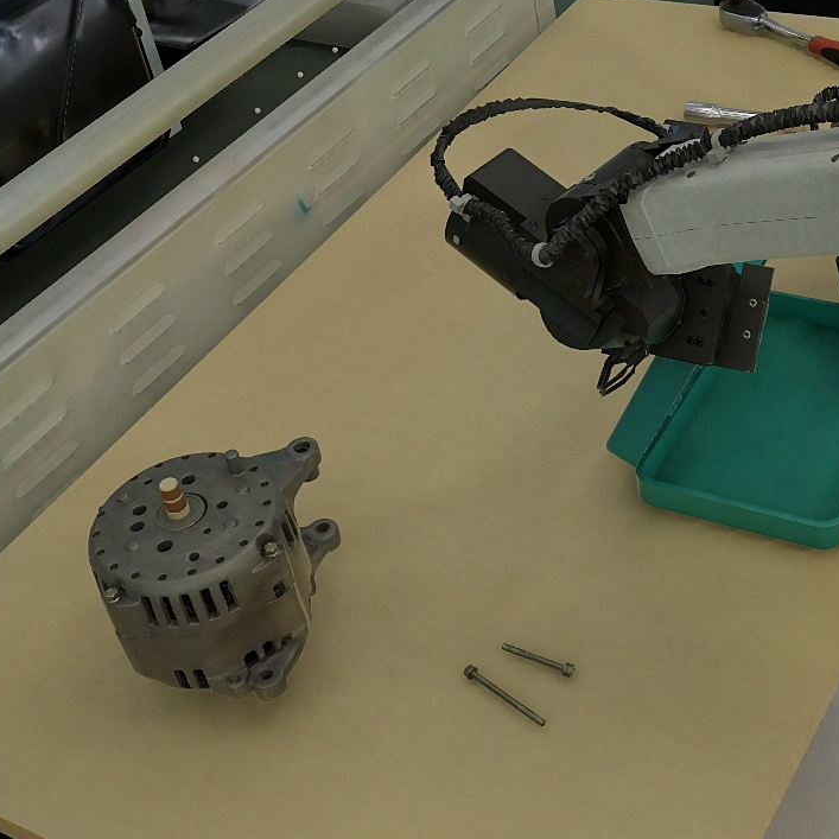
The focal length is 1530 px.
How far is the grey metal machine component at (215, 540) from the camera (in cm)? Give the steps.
Real span ≈ 13.5 cm
Endpoints: (89, 560), (300, 528)
Span in pixels = sqrt((300 - 89)^2 + (560 - 528)^2) = 213 px
Depth = focal length * real span / span in pixels = 1530 * 13.5 / 213 = 97.0 cm
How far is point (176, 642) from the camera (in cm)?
96.7
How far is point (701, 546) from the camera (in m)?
1.102
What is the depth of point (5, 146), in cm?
130.4
